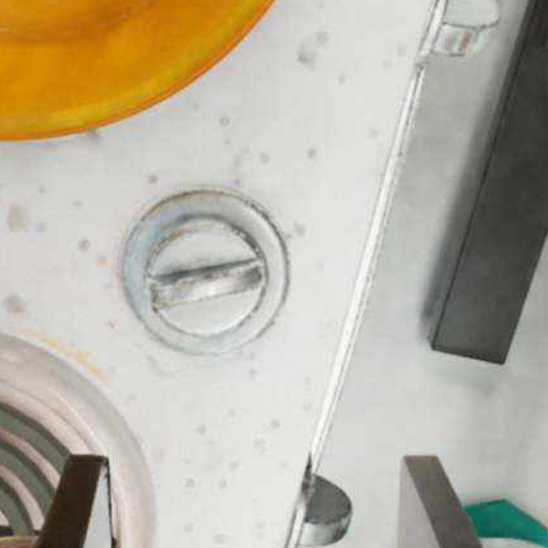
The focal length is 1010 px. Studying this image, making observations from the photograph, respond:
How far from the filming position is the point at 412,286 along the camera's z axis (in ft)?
3.00

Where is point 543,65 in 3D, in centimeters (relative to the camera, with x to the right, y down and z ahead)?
(20.7, -15.9, 80.5)

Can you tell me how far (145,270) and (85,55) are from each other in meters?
0.07

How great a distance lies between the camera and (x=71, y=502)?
15.9cm

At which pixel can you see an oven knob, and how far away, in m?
[324,517], 0.379 m

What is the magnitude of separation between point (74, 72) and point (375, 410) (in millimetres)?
716

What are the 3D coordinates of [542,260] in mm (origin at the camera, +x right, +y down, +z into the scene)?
(238, -11, 911)

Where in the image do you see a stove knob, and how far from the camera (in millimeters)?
(193,283), 296 millimeters

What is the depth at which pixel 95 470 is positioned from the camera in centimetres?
16.9

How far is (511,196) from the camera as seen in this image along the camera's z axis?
83.0 cm

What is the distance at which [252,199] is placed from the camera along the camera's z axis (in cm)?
30.9

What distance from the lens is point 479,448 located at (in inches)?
37.68

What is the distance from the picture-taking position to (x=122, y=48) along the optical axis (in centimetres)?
26.8

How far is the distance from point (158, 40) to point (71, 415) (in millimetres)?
121

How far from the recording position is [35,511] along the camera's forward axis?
32.9cm
